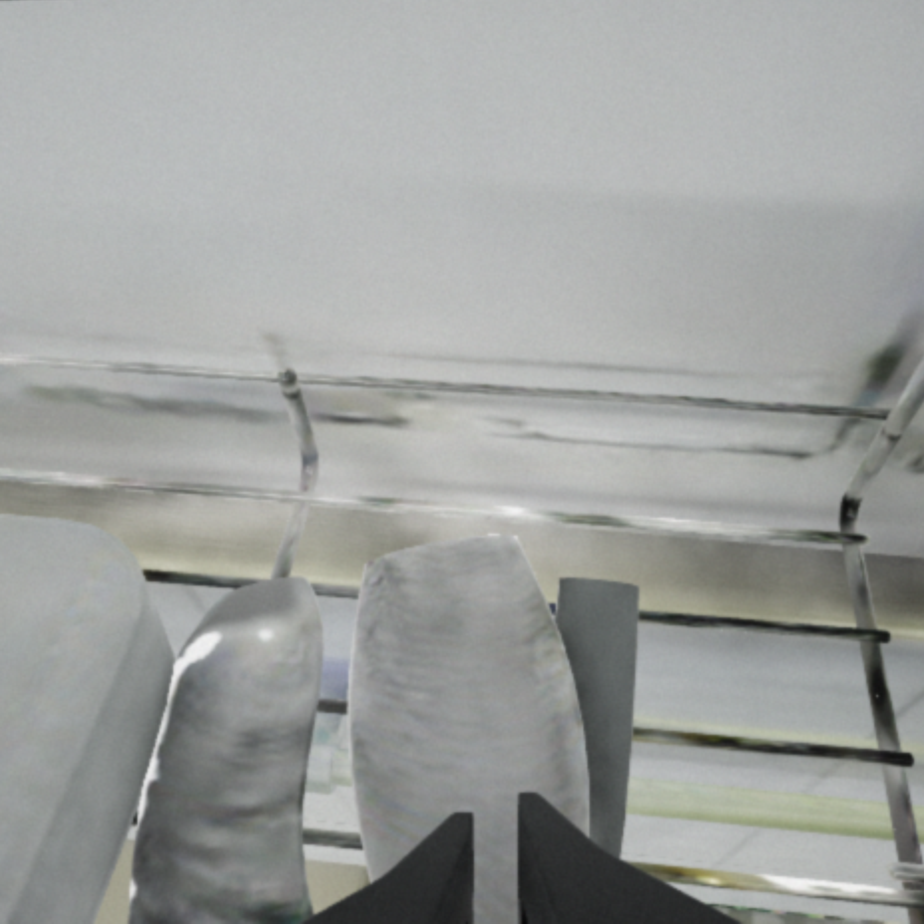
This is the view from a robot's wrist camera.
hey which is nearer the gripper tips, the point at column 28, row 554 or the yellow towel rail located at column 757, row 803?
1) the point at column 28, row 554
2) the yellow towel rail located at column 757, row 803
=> 1)
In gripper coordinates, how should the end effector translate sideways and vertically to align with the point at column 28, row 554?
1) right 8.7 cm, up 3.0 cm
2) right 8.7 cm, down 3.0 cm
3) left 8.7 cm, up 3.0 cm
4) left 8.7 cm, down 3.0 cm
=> 3)
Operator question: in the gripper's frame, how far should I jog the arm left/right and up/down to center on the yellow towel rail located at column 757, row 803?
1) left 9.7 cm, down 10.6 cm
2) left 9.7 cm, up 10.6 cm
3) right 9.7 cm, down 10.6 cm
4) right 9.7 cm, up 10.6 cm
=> 3)
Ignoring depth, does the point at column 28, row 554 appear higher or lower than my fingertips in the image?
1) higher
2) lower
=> 1)
